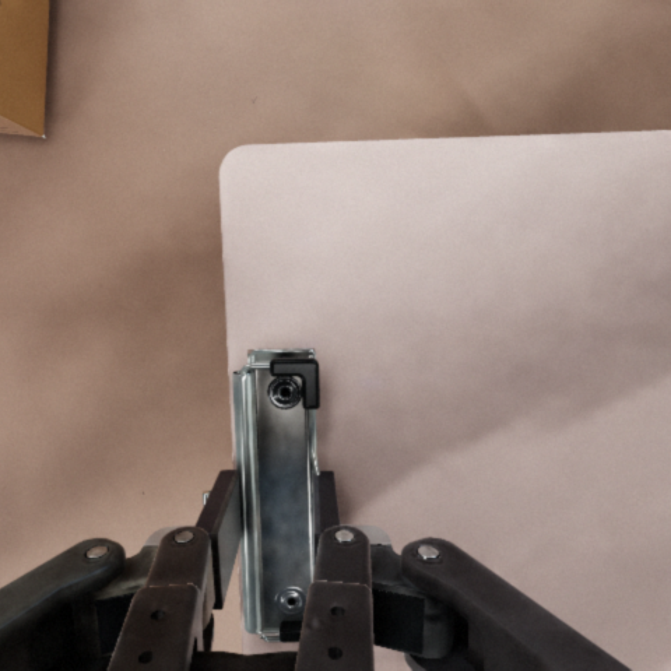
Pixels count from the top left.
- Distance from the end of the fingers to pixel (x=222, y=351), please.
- approximately 37.4 cm
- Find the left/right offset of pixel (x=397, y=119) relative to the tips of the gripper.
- right 9.5 cm
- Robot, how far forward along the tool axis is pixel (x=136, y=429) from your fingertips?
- approximately 36.6 cm
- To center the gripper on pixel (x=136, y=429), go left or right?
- left
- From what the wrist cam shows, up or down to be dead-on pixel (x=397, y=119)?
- up
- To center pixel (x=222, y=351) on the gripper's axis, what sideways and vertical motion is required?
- left 8.7 cm, down 2.0 cm
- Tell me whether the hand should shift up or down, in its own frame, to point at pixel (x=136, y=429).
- down
